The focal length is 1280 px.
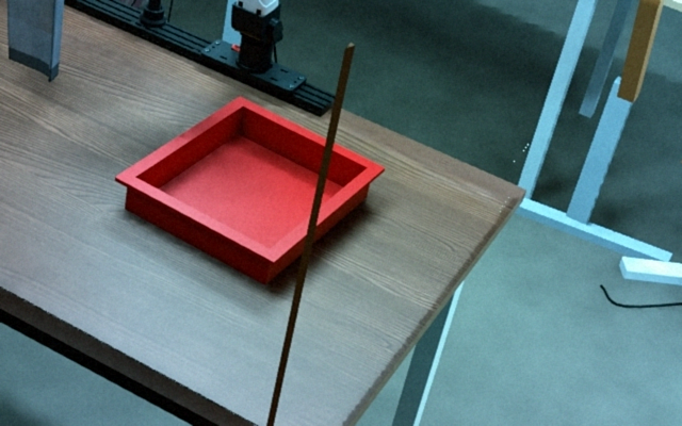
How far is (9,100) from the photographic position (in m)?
2.214

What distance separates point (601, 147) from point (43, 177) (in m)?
1.823

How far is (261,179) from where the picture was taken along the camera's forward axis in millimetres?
2157

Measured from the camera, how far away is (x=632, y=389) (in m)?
3.095

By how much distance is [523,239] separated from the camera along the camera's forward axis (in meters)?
3.514

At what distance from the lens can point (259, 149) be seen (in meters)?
2.228

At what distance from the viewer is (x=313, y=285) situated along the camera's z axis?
6.446 ft

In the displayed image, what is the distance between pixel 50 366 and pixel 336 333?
1.116m

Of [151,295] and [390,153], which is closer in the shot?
[151,295]

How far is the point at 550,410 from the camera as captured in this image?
2980mm

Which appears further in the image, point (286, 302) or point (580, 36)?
point (580, 36)

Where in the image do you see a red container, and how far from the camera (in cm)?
[234,167], 217.0 cm

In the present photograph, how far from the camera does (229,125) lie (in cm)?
220.8

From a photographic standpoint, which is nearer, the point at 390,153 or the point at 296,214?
the point at 296,214

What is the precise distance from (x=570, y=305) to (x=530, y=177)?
0.454m

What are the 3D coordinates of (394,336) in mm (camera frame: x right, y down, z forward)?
(80, 184, 1906)

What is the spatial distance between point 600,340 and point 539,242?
1.294 feet

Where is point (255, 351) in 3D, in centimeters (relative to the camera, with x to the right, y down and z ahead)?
(-12.2, 19.8, 182.2)
